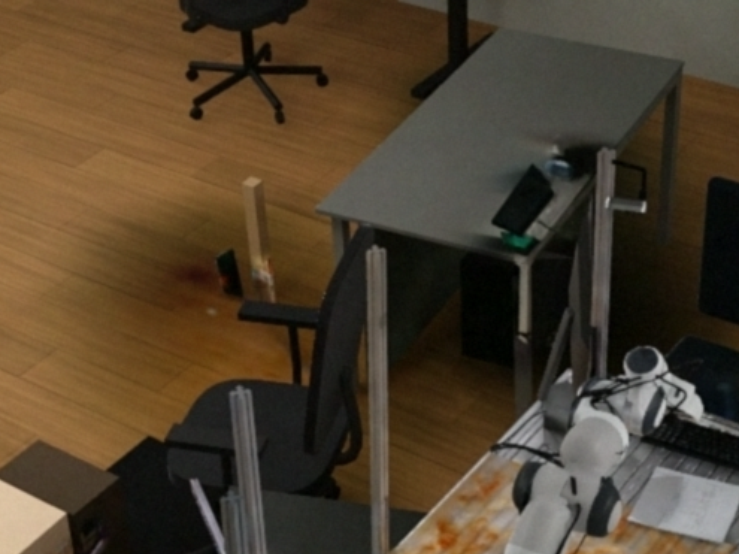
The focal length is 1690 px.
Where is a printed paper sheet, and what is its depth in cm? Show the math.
Location: (709, 514)
Edge pixels: (642, 494), (734, 516)
Apparent size = sqrt((734 - 642)^2 + (516 - 494)^2) = 95 px
Physical size: about 22.1 cm
Distance from the camera = focal length * physical size / apparent size = 1690 * 22.1 / 95 = 393.1 cm
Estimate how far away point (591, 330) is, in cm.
384.4
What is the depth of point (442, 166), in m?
5.366
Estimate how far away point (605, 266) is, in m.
3.745
